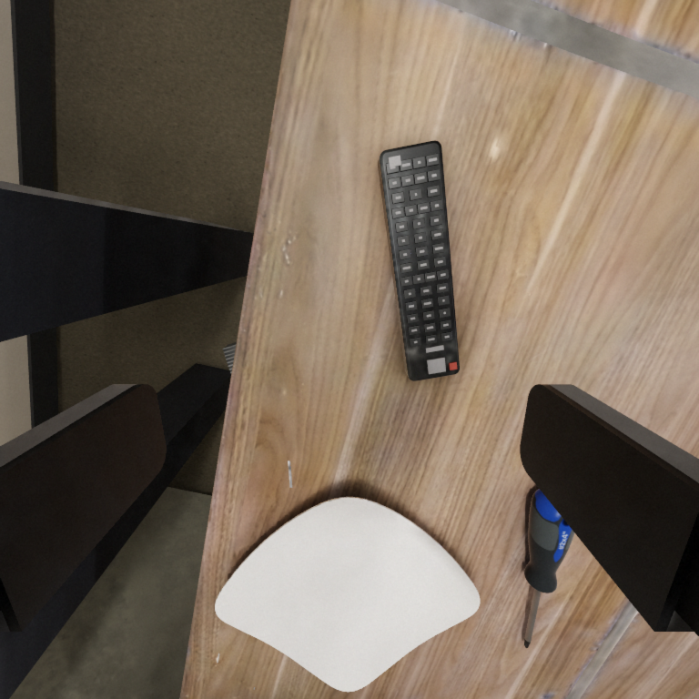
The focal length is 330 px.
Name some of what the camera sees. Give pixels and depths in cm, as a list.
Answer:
- black tv remote [410,222]: 22.4 cm
- white plate [344,561]: 32.9 cm

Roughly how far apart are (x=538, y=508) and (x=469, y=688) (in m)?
0.293

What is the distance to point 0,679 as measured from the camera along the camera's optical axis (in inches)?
16.20

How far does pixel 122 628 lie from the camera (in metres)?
0.873

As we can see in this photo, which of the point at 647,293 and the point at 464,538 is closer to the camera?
the point at 647,293

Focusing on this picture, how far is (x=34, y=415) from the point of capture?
1.129m

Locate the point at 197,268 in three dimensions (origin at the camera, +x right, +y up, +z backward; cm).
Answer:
(-33.2, 17.6, -71.2)

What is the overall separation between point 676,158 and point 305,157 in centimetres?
26.3

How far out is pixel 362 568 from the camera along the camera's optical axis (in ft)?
1.090

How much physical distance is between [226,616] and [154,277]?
0.497 meters

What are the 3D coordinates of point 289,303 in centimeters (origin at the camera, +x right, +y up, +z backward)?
(-4.7, 3.6, -25.8)

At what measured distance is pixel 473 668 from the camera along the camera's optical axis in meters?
0.388

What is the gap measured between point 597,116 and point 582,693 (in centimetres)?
62.3

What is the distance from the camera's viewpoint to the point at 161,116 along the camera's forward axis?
981mm

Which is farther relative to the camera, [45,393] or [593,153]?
[45,393]

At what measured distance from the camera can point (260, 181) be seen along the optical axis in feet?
3.400

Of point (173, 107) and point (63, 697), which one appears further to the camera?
point (173, 107)

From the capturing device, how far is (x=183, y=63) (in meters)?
0.943
